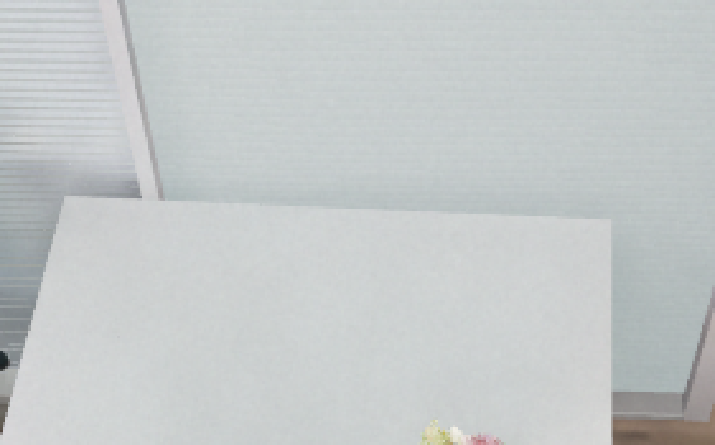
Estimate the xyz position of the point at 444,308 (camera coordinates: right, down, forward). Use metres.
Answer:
(0.151, 0.151, 2.652)

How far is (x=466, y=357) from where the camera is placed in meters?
2.59

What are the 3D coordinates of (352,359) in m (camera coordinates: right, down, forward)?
(-0.009, 0.235, 2.593)

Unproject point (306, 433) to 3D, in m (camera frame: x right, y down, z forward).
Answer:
(-0.084, 0.350, 2.503)

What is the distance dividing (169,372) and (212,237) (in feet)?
0.98

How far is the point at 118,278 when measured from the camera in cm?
272.6

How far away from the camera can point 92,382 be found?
258.5 cm

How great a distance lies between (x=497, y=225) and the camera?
276.5 centimetres

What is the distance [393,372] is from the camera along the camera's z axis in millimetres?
2573

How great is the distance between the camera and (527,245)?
273.3 centimetres

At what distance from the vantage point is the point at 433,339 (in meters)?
2.61

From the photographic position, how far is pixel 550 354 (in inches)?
101.67

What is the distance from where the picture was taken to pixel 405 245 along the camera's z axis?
2745 mm
